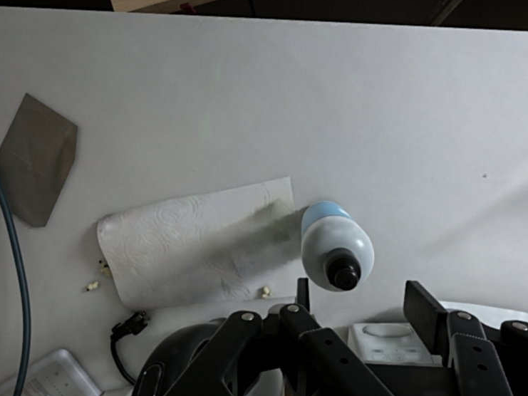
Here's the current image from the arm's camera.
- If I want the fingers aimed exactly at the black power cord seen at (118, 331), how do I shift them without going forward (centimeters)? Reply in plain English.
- 30.5 cm to the left and 17.2 cm down, then it's aligned.
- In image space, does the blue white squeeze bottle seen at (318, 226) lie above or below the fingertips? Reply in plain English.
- The blue white squeeze bottle seen at (318, 226) appears above the fingertips in the photo.
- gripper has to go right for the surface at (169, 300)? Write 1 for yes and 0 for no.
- 0
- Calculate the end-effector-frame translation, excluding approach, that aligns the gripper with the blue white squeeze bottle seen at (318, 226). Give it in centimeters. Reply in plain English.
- 1.7 cm to the left and 2.2 cm up, roughly.
